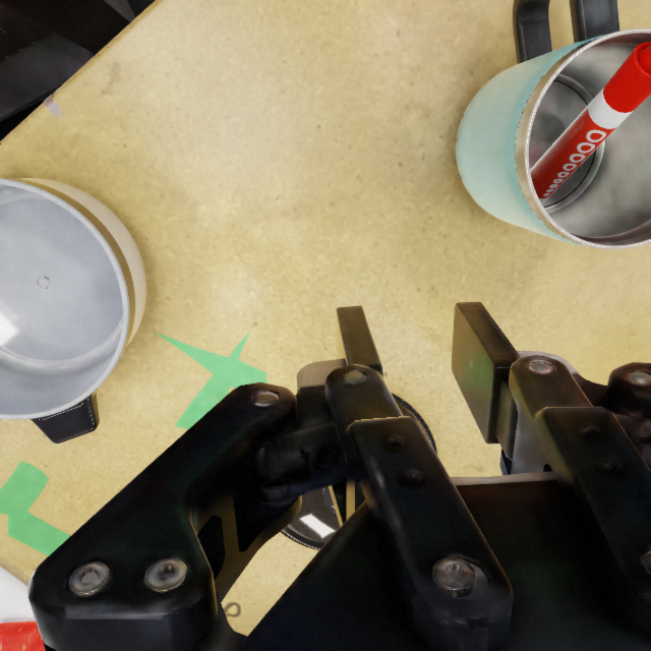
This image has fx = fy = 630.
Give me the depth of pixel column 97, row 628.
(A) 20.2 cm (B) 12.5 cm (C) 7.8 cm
(C) 7.8 cm

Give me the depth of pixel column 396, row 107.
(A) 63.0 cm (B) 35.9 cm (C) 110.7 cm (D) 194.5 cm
(B) 35.9 cm

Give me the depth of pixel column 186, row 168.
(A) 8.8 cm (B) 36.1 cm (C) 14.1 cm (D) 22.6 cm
(B) 36.1 cm

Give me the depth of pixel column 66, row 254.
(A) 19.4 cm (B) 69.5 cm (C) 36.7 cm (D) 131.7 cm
(C) 36.7 cm

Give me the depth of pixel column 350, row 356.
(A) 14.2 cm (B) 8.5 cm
(A) 14.2 cm

